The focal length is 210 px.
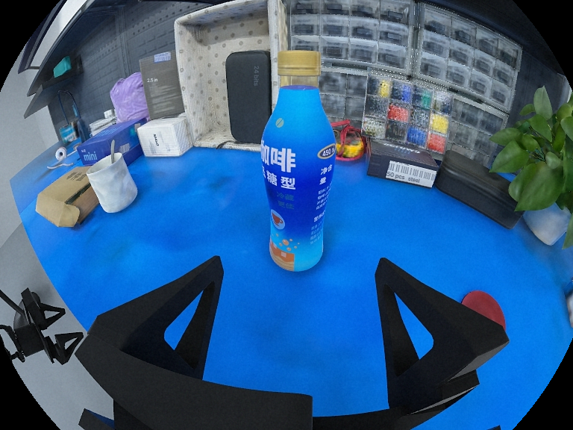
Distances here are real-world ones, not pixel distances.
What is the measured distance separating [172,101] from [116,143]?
0.642 feet

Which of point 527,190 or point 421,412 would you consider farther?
point 527,190

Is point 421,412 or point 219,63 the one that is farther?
point 219,63

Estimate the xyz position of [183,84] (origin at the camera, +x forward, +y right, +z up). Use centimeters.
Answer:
(40.3, -24.3, 30.8)

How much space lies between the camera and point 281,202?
171mm

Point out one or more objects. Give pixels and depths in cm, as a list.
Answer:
- clear assortment box (406, 107): 34.2 cm
- grey drawer cabinet (448, 48): 25.5 cm
- green plant (518, 141): 21.5 cm
- small white box (175, 143): 45.6 cm
- blue drink bottle (293, 230): 19.0 cm
- white mug (104, 175): 27.1 cm

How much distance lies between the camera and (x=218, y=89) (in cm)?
46.9

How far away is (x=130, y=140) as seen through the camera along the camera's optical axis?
458 millimetres

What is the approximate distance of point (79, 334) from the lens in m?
0.238

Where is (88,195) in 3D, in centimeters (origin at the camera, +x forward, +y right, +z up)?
(30.9, -40.9, 4.1)

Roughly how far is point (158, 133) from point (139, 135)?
0.080m

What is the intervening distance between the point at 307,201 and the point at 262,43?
0.423 meters

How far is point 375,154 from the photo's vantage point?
358 mm

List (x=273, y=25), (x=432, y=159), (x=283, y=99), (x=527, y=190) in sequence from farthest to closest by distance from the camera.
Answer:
(x=432, y=159)
(x=273, y=25)
(x=527, y=190)
(x=283, y=99)

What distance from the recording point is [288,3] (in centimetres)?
29.7

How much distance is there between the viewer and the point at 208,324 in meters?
0.096

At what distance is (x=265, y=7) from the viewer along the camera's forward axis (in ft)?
0.924
